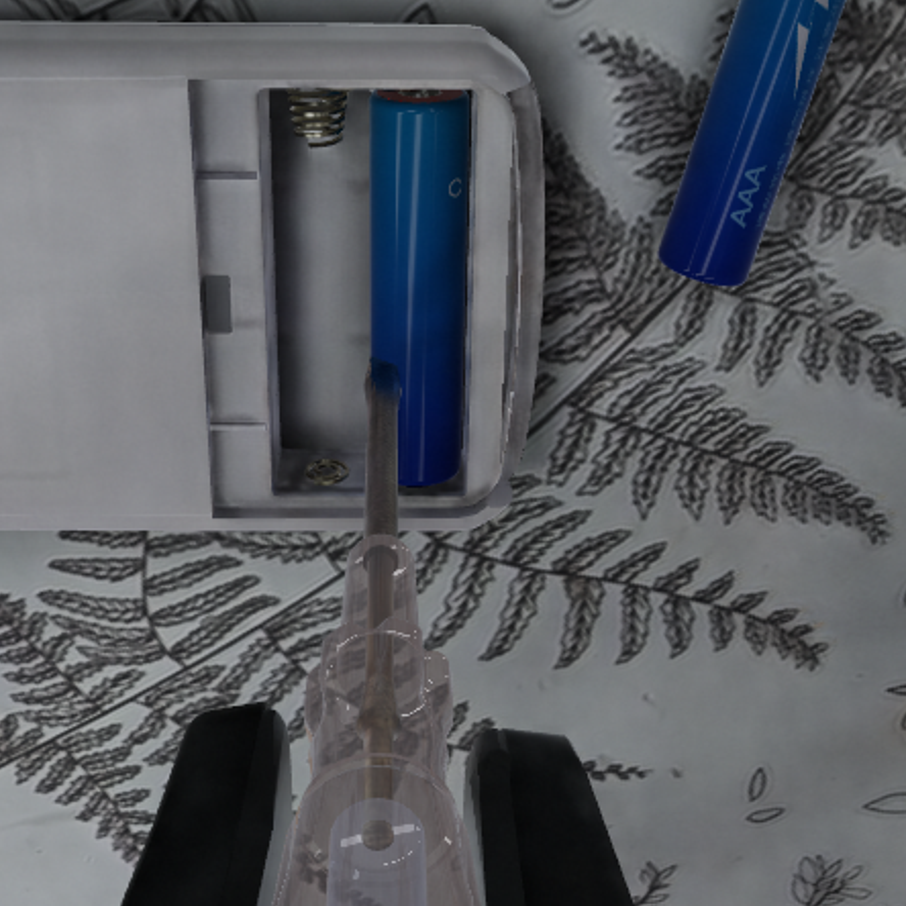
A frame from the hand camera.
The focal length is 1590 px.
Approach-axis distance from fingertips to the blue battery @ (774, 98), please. 8.7 centimeters along the approach axis.
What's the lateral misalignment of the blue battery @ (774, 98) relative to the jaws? Approximately 3.9 centimeters right.
